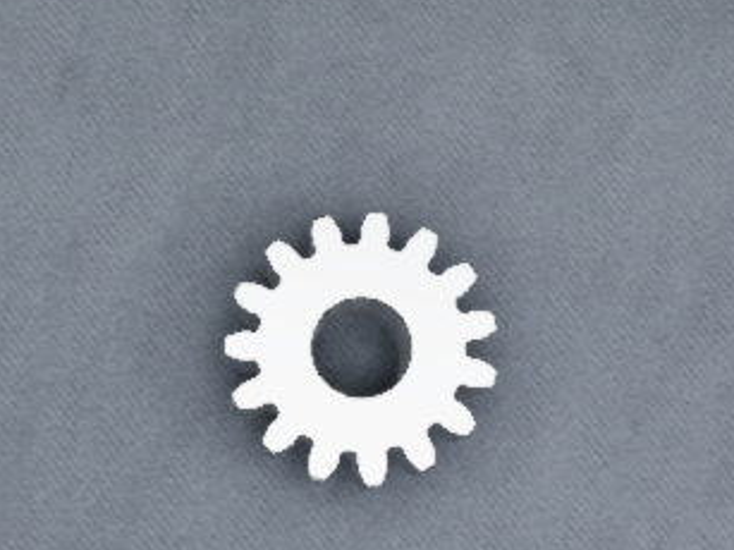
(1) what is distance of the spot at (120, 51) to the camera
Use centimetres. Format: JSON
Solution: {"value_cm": 33.7}
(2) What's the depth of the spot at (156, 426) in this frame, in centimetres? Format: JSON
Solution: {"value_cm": 32.9}
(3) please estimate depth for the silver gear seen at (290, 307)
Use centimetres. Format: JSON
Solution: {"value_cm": 30.7}
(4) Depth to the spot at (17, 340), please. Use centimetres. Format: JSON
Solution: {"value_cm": 33.0}
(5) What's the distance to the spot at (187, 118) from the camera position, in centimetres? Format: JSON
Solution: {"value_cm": 33.6}
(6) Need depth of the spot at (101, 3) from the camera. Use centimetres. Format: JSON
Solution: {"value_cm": 33.7}
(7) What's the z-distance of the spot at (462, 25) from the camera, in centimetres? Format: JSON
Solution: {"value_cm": 34.0}
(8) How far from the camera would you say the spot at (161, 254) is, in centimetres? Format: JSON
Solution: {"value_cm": 33.3}
